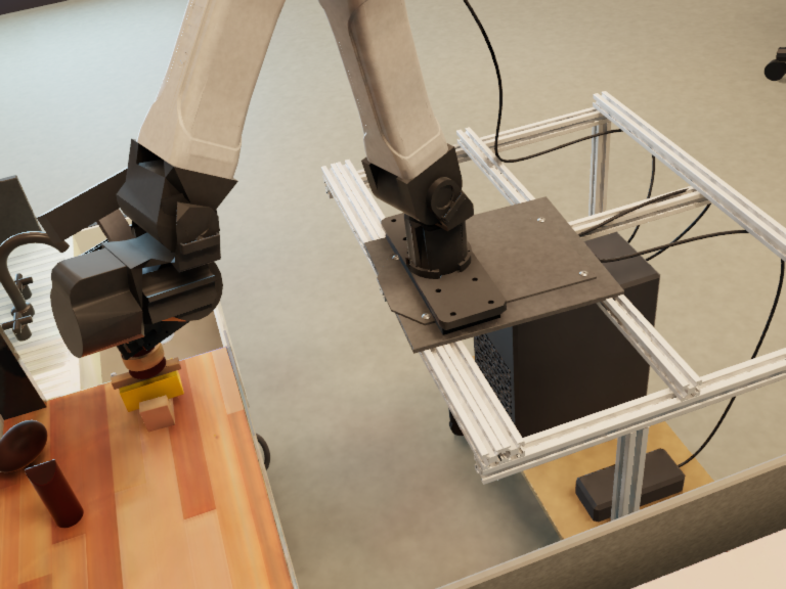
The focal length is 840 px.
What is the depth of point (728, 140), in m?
2.197
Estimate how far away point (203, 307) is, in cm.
67.2
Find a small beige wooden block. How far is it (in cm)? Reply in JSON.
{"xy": [150, 411], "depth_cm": 85.3}
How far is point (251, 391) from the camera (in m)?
1.672
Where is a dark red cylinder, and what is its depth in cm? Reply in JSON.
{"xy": [72, 512], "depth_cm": 77.9}
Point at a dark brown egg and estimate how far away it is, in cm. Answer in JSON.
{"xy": [25, 444], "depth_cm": 83.1}
